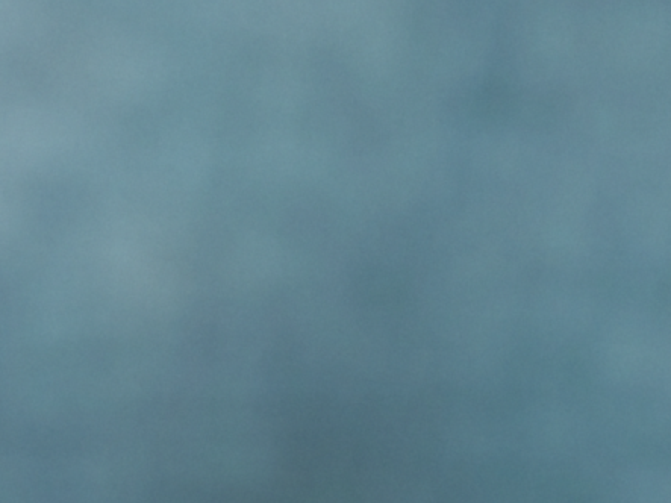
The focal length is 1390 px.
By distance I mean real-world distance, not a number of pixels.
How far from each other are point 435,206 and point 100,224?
4.2 cm

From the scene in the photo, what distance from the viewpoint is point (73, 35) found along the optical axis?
0.17 meters

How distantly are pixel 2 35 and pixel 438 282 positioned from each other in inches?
2.46

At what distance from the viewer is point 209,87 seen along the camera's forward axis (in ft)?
0.57

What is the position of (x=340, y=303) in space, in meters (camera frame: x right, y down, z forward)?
(0.001, 0.007, 0.176)

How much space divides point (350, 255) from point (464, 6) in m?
0.03

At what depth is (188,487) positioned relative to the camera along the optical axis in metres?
0.18

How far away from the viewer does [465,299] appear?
176 mm

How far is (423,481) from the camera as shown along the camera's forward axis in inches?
6.98

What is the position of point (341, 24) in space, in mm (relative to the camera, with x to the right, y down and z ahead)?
(1, -28, 173)

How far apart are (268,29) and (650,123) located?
4.9cm

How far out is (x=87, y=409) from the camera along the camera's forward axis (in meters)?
0.17

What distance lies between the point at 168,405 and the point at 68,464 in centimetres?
1.5

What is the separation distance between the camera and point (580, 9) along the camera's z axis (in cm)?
17.4

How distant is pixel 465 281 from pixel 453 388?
0.01 m

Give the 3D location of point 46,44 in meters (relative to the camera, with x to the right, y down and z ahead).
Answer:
(-0.036, -0.026, 0.172)

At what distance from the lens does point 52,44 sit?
0.17 metres

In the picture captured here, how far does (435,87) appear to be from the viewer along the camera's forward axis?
17.4 cm
